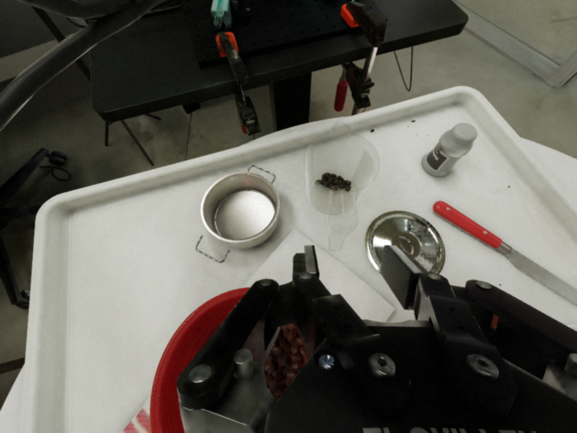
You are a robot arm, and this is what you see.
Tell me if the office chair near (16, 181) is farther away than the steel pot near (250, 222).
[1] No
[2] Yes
2
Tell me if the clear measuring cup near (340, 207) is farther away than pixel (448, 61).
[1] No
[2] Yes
1
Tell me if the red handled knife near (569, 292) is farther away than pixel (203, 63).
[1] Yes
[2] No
2
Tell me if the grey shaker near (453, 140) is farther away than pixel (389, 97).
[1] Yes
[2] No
2
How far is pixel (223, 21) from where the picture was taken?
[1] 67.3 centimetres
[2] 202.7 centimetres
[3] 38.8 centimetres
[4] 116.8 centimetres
3
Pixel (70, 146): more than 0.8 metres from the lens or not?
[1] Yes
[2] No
1
